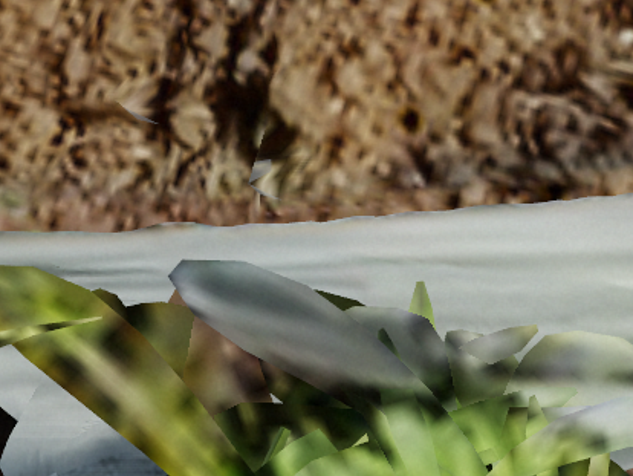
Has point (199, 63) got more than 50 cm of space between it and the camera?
no
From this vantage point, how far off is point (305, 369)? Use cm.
11.7 cm
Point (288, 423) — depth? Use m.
0.132 m
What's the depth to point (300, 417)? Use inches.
5.2 in
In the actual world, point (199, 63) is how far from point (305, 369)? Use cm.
13.7 cm
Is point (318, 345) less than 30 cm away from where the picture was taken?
yes
